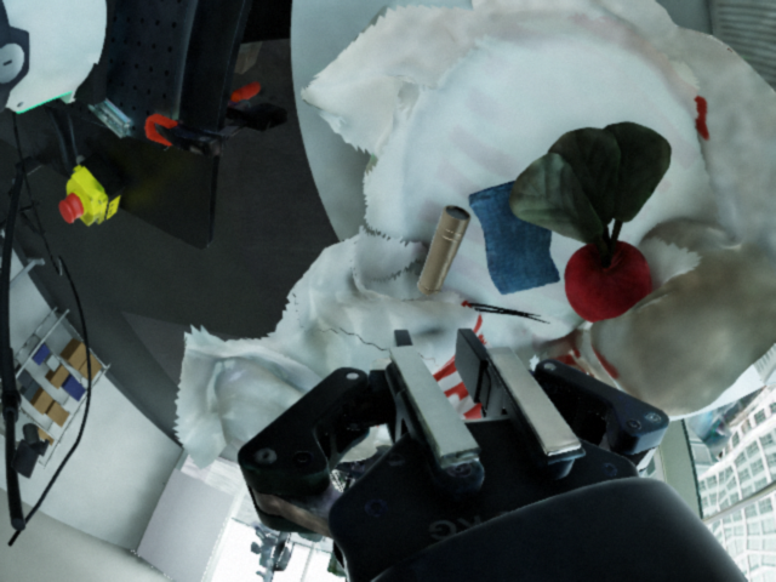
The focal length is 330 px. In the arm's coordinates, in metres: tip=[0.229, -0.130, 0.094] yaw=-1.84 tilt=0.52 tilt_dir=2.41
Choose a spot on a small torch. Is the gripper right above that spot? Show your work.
Small torch: pixel (438, 273)
Going straight down, the gripper lands at: (451, 201)
Gap right in the image ≈ -0.003 m
Gap up in the image ≈ -0.066 m
Image right, in the arm's axes = (cos(yaw), sin(yaw)) = (cos(-1.84), sin(-1.84)) = (-0.266, -0.964)
Image up, in the arm's axes = (-sin(yaw), cos(yaw)) = (0.964, -0.266)
Move = gap right × image right + gap up × image up = -0.003 × (-0.266, -0.964) + (-0.066) × (0.964, -0.266) = (-0.063, 0.020) m
Goal = tip + move = (0.229, -0.130) + (-0.063, 0.020) = (0.166, -0.110) m
Distance to move = √((-0.063)² + 0.020²) = 0.066 m
Lined up (within 0.02 m)? 0.066 ≥ 0.02, so no
